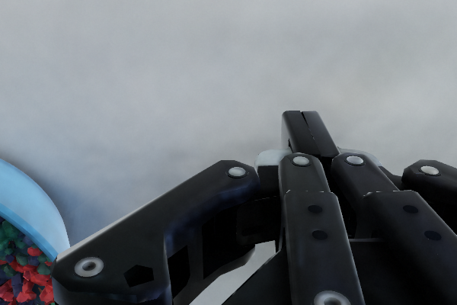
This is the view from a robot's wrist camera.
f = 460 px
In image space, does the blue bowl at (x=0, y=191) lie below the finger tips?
yes
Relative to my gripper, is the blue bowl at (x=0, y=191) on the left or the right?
left
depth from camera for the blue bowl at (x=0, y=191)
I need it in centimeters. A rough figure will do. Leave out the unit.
20
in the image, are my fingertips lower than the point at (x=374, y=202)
no
